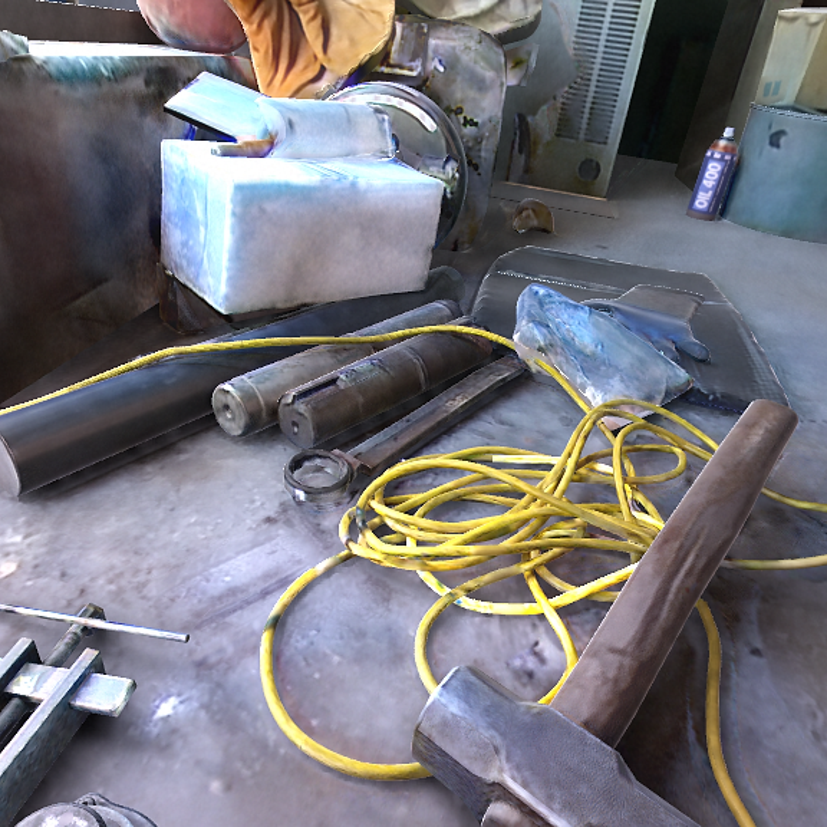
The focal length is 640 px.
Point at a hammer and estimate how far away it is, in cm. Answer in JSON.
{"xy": [468, 711], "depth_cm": 26.0}
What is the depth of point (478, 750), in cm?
25.1
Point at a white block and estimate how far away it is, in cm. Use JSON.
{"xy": [233, 259], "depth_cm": 53.0}
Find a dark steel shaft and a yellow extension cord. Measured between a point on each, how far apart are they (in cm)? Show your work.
Dark steel shaft: pixel (362, 379), depth ≈ 49.8 cm
Yellow extension cord: pixel (642, 531), depth ≈ 40.0 cm
Offset in the image plane ≈ 20.6 cm
Depth offset = 49.8 - 40.0 = 9.8 cm
Total distance = sqrt(offset in the image plane^2 + depth offset^2) = sqrt(20.6^2 + 9.8^2) = 22.8 cm
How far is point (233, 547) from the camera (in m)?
0.39
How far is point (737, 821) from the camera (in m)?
0.28
